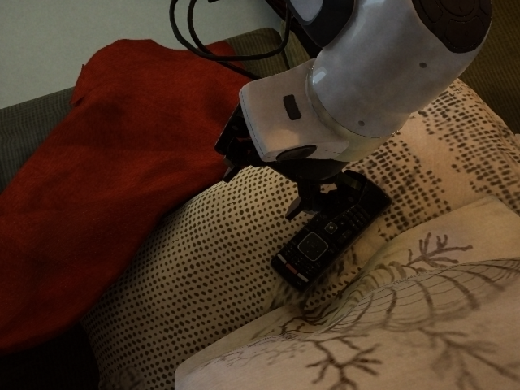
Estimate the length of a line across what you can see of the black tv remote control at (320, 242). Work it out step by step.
Physical size: about 15.0 cm
Opposite edges: (283, 280), (378, 185)
Apparent size = sqrt((378 - 283)^2 + (280 - 185)^2) = 134 px
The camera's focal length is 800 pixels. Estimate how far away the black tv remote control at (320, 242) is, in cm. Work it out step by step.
Depth = focal length * physical size / apparent size = 800 * 15.0 / 134 = 89.6 cm
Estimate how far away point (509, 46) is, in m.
1.14
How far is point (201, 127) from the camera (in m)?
1.10
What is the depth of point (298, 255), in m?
0.88
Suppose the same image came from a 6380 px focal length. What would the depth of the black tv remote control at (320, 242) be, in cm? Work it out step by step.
Depth = focal length * physical size / apparent size = 6380 * 15.0 / 134 = 714.2 cm
